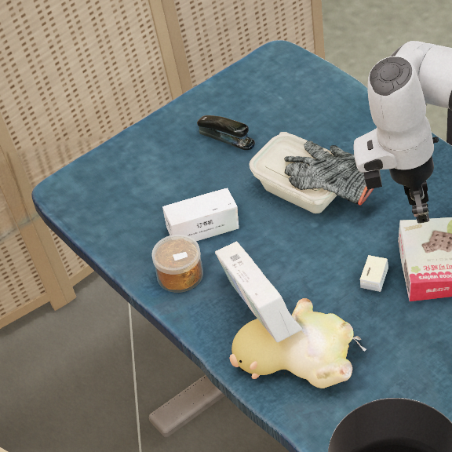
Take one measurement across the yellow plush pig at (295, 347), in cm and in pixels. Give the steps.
Real span ~ 19.4 cm
Edge pixels: (251, 321), (349, 378)
Span in the image = sqrt((349 - 251)**2 + (378 - 321)**2) = 113 px
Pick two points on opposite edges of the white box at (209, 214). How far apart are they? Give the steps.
Real span ~ 13.7 cm
Edge pixels: (166, 227), (236, 207)
Span in the image = sqrt((236 - 166)**2 + (227 - 207)**2) = 73 px
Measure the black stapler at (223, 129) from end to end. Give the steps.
Real span ~ 12.0 cm
Edge pixels: (198, 120), (254, 140)
Span in the image = sqrt((254 - 198)**2 + (140 - 120)**2) = 59 px
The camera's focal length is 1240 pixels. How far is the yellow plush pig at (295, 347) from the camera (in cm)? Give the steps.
Distance = focal length * real span / span in the image = 1240 * 19.4 / 113 = 212.9 cm
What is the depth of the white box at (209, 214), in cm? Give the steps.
Distance = focal length * real span / span in the image = 1240 * 13.7 / 73 = 232.7 cm
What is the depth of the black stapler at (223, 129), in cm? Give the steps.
Distance = focal length * real span / span in the image = 1240 * 12.0 / 59 = 252.2 cm
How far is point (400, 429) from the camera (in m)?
0.867
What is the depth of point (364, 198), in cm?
230.6
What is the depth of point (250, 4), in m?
3.154
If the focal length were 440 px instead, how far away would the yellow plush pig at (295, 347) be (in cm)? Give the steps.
Distance = focal length * real span / span in the image = 440 * 19.4 / 113 = 75.5 cm
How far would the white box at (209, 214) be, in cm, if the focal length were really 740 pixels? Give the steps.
Distance = focal length * real span / span in the image = 740 * 13.7 / 73 = 138.9 cm
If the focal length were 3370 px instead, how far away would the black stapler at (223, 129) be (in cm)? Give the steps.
Distance = focal length * real span / span in the image = 3370 * 12.0 / 59 = 685.4 cm
